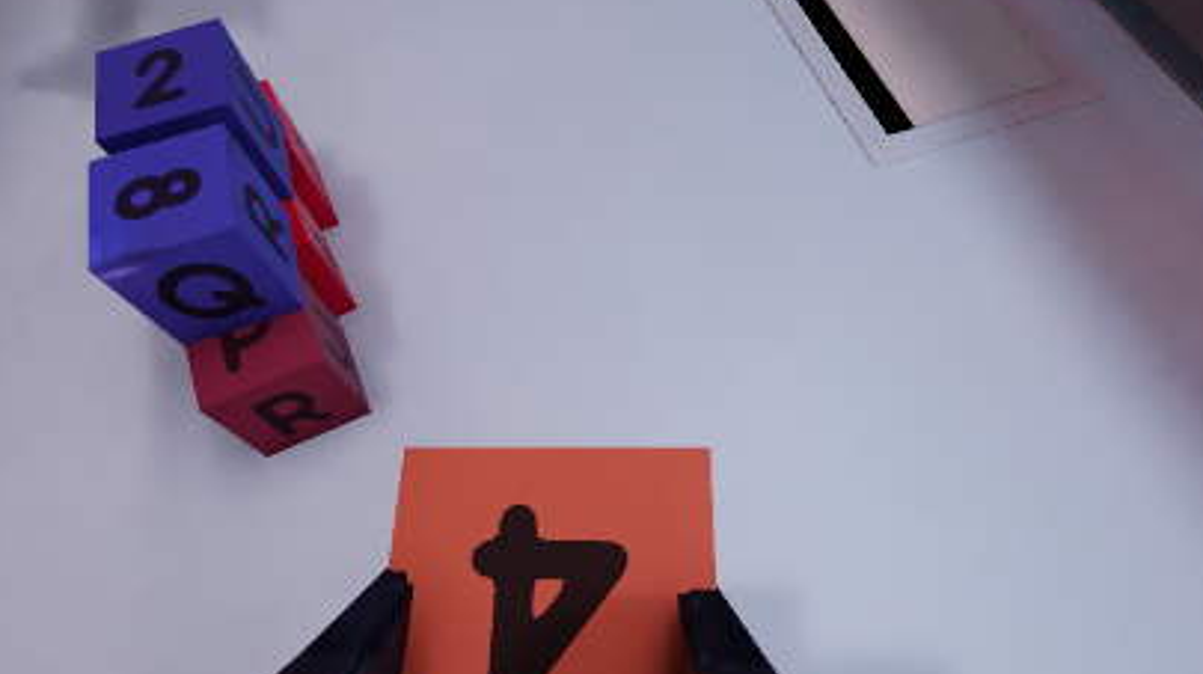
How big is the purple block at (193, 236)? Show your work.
Physical span ≈ 7.4 cm
Endpoints: (89, 267), (284, 210)
Span in pixels = √((284 - 89)² + (267 - 210)²) = 203 px
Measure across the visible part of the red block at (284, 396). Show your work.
Physical span ≈ 5.4 cm
Endpoints: (249, 326), (305, 438)
Span in pixels = √((305 - 249)² + (438 - 326)²) = 125 px
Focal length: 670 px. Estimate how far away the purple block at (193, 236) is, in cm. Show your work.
Distance from the camera = focal length × physical span / span in pixels = 670 × 7.4 / 203 = 24.4 cm
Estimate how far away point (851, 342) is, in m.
0.29
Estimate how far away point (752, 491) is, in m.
0.27
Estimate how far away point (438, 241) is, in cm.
33.3
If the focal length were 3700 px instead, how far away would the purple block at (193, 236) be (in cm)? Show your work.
Distance from the camera = focal length × physical span / span in pixels = 3700 × 7.4 / 203 = 134.9 cm
